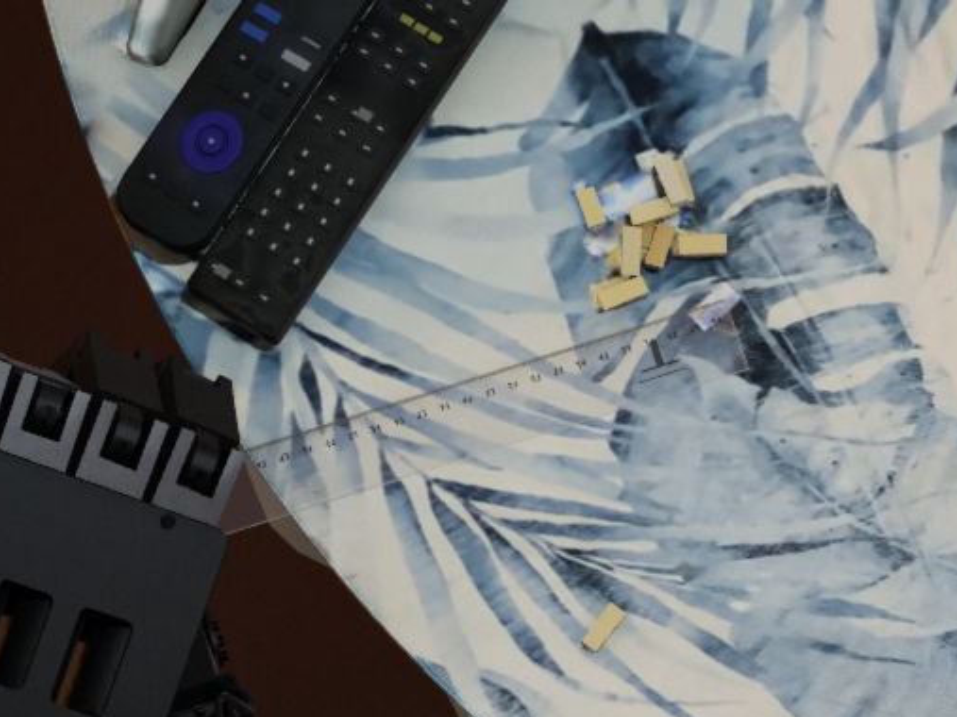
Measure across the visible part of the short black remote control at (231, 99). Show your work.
Actual span ≈ 4.3 cm
Endpoints: (192, 73), (284, 135)
Span in pixels = sqrt((284 - 192)^2 + (135 - 73)^2) = 111 px
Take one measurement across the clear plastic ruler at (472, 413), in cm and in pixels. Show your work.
Actual span ≈ 2.9 cm
Endpoints: (462, 381), (484, 452)
Span in pixels = sqrt((484 - 462)^2 + (452 - 381)^2) = 74 px
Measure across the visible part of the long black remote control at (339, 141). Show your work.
Actual span ≈ 4.2 cm
Endpoints: (300, 115), (390, 175)
Span in pixels = sqrt((390 - 300)^2 + (175 - 115)^2) = 108 px
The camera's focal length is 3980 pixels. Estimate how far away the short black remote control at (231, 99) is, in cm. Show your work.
Distance from the camera = focal length * actual span / span in pixels = 3980 * 4.3 / 111 = 154.2 cm
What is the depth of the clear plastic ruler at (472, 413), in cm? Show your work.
Distance from the camera = focal length * actual span / span in pixels = 3980 * 2.9 / 74 = 156.0 cm
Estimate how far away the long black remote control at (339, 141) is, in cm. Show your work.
Distance from the camera = focal length * actual span / span in pixels = 3980 * 4.2 / 108 = 154.8 cm
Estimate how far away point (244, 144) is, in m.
1.53
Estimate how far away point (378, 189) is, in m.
1.54
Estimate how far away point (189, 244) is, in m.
1.53
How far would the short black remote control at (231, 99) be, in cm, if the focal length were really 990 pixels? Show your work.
Distance from the camera = focal length * actual span / span in pixels = 990 * 4.3 / 111 = 38.4 cm
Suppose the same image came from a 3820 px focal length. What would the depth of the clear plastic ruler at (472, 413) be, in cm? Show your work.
Distance from the camera = focal length * actual span / span in pixels = 3820 * 2.9 / 74 = 149.7 cm
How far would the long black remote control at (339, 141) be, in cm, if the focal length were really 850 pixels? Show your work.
Distance from the camera = focal length * actual span / span in pixels = 850 * 4.2 / 108 = 33.1 cm
